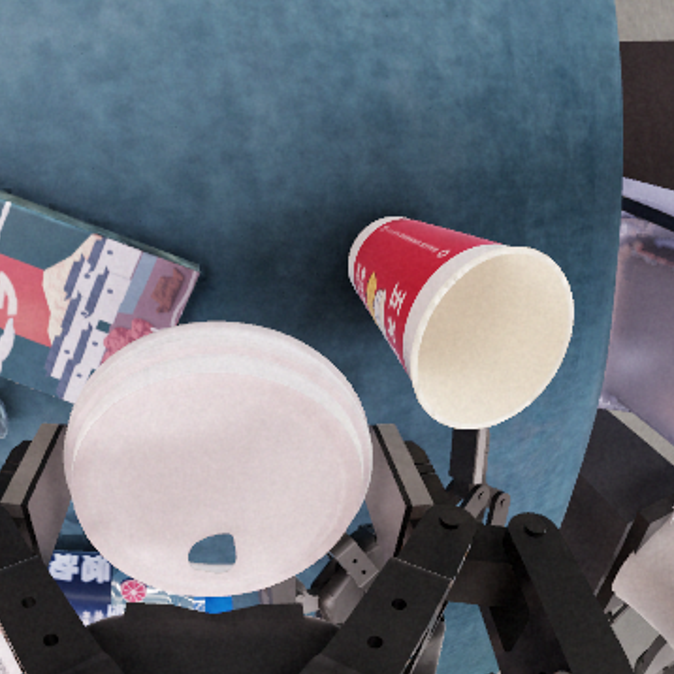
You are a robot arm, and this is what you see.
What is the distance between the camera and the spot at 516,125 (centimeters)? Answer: Approximately 29.8 centimeters
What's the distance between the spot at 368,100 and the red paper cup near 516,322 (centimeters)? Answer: Approximately 13.7 centimeters
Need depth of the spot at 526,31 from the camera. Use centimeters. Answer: Approximately 27.5 centimeters
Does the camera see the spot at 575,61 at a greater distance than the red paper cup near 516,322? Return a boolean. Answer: True
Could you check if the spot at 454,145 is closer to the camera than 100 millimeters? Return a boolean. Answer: False
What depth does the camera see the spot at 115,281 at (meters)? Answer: Approximately 0.248 meters
